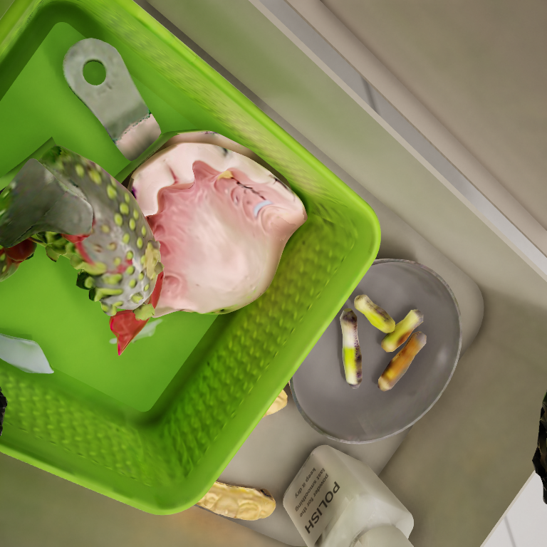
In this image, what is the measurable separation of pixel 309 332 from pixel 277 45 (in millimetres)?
99

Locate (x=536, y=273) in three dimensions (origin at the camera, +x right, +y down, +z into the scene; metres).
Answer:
(0.105, 0.000, 0.239)

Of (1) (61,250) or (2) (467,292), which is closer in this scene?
(1) (61,250)

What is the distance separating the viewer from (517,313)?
0.31m

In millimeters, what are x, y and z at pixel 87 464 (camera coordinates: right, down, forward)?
(-64, 66, 207)

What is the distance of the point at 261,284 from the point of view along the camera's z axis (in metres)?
0.24

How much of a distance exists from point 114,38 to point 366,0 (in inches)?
4.04

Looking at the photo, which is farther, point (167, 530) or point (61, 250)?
point (167, 530)

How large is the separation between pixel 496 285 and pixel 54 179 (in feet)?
0.72

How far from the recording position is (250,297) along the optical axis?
0.790 ft

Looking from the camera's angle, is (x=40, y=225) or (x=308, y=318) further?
(x=308, y=318)

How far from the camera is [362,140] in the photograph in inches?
8.72

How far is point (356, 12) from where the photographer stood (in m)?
0.17

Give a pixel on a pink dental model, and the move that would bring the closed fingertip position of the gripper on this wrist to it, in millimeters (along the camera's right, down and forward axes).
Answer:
(232, 247), offset (-15, -29, 131)

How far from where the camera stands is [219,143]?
9.16 inches

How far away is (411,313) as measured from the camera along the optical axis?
0.30 m

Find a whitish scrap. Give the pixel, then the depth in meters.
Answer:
(26,349), 0.234 meters

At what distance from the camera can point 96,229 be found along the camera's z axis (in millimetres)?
193

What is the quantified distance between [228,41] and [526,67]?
11.0 cm

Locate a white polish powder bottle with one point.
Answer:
(326, 496)
